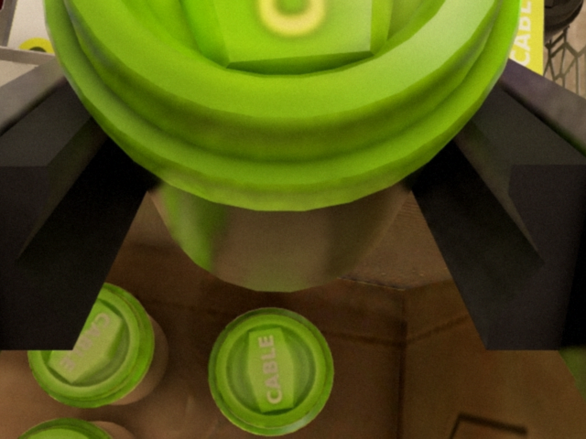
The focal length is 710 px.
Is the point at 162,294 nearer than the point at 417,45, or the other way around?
the point at 417,45

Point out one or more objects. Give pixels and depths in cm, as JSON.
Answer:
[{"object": "green-lidded canister", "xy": [285, 381], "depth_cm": 28.1}]

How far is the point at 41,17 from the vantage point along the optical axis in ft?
0.86

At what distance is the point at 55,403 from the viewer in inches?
13.57

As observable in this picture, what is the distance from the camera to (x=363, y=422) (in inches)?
13.68

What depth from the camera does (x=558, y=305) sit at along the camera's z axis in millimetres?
71

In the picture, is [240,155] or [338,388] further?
[338,388]

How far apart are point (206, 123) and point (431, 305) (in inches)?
11.03

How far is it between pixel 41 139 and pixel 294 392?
22.4 cm

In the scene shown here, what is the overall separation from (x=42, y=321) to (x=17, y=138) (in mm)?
19

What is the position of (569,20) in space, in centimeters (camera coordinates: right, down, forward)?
(13.4, -9.7, 34.8)

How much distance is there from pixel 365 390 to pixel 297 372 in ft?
0.26

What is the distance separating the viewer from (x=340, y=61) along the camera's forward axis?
0.07 metres

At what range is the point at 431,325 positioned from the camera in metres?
0.33

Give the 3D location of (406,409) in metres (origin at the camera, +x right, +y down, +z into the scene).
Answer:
(0.054, 0.091, 0.339)

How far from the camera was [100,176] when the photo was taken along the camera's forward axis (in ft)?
0.32

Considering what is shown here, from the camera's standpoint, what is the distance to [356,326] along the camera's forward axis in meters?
0.36

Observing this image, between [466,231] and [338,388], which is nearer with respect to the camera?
[466,231]
